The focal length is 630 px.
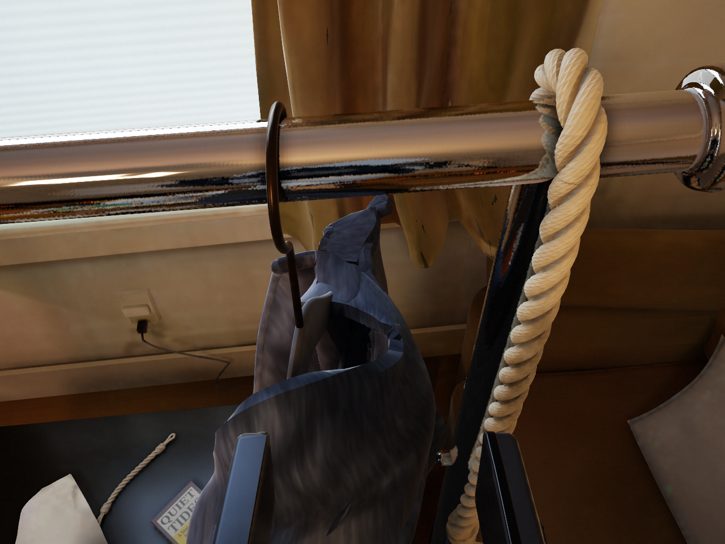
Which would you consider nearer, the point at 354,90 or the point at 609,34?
the point at 354,90

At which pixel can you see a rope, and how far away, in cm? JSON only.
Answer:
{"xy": [577, 89], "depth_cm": 15.5}

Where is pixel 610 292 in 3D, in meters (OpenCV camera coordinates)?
(0.547, 0.044, 1.393)

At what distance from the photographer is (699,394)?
1.26 metres

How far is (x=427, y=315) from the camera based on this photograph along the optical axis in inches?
75.81

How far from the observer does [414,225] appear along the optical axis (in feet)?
3.90

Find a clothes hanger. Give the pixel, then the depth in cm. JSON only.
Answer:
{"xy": [304, 338], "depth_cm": 22.4}

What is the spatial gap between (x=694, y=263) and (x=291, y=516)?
54.80 inches

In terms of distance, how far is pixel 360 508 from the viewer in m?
0.20

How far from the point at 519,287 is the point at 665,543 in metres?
1.27

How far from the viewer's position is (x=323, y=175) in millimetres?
162

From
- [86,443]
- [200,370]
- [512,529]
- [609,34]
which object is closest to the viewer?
[512,529]

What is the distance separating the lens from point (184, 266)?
5.334 ft

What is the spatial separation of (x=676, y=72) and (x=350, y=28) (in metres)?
0.74

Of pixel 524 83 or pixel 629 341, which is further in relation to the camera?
pixel 629 341

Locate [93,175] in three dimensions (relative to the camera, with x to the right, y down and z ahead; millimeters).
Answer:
(-67, -24, 157)

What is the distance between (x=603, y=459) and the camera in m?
1.34

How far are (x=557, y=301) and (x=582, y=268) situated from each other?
1.26m

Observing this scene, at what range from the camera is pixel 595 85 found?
0.15 m
